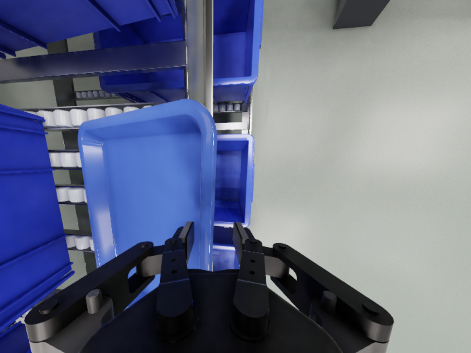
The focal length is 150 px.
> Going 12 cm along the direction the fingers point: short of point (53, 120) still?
yes
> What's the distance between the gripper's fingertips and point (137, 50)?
roughly 29.1 cm
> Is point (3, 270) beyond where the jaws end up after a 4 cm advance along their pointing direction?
yes
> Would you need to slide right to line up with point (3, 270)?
no
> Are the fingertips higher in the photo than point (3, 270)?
yes
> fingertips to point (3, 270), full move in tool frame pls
31.2 cm left, then 8.9 cm down, then 6.9 cm forward
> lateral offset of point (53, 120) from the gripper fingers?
29.3 cm left
